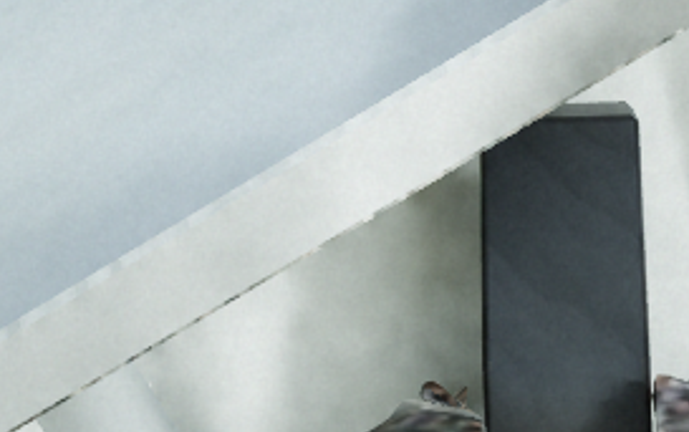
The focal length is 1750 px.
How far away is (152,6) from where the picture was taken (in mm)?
88

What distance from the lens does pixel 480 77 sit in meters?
0.06

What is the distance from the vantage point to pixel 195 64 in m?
0.08

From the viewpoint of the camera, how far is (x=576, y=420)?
0.14 m

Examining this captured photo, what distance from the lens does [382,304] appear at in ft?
0.62

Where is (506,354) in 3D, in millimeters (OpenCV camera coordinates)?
(13, 11, 145)

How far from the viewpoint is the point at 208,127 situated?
0.227 feet

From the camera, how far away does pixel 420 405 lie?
5.46 inches

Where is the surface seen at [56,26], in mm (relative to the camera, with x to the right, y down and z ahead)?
(-15, -10, 95)

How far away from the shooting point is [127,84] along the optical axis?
7.9cm

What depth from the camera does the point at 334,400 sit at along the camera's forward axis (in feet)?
0.63

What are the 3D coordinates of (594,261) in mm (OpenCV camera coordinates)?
(21, 4, 147)
